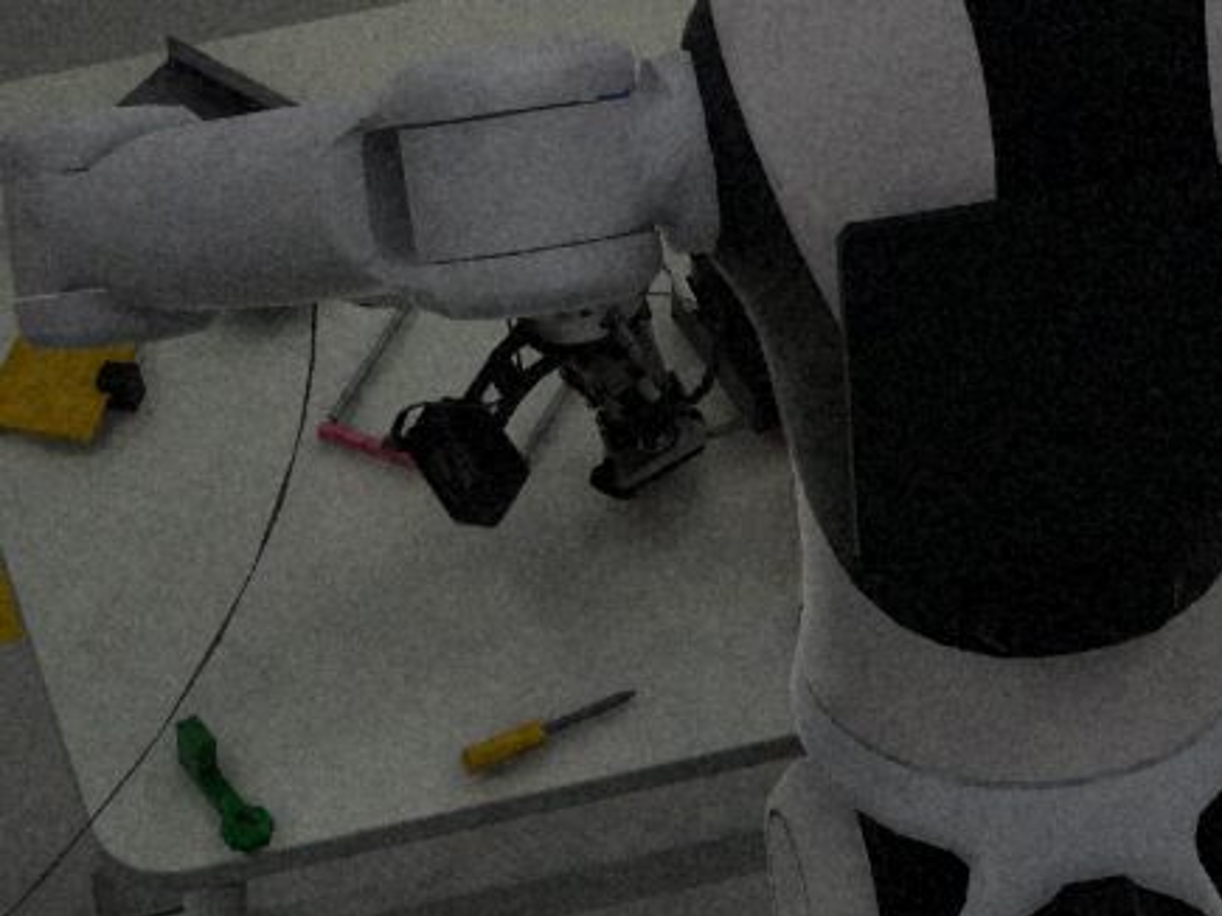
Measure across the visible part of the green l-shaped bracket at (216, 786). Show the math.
True size ≈ 7.8 cm
Edges: (177, 731), (261, 848)
Apparent size = √((261 - 177)² + (848 - 731)²) = 144 px
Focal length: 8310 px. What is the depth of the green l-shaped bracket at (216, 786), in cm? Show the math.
Distance = focal length × true size / apparent size = 8310 × 7.8 / 144 = 450.1 cm
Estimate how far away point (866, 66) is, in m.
3.754
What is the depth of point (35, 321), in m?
4.003
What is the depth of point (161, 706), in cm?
437.5
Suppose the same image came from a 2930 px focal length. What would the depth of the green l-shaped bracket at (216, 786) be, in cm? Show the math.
Distance = focal length × true size / apparent size = 2930 × 7.8 / 144 = 158.7 cm
